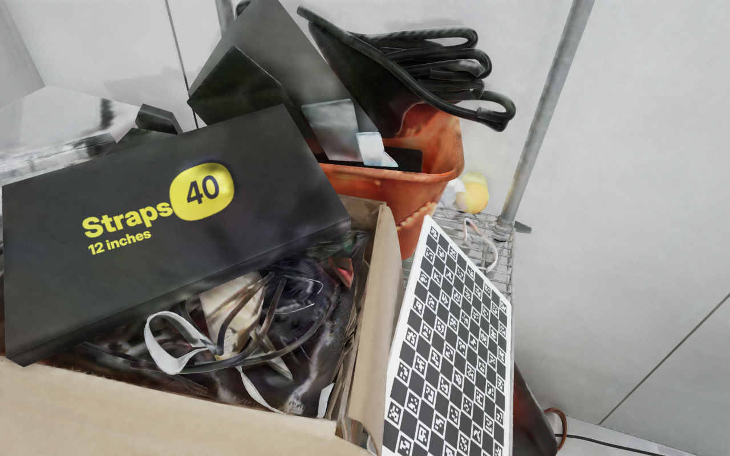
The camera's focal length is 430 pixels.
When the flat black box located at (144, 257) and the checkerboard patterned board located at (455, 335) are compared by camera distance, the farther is the checkerboard patterned board.
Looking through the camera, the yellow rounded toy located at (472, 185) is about 0.758 meters away.
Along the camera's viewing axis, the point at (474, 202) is 0.752 meters out.
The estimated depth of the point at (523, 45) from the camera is 0.643 meters.
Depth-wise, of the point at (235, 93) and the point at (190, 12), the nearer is the point at (235, 93).
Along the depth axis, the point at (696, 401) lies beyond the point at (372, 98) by 0.420 meters.
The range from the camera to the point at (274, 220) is 0.361 meters.
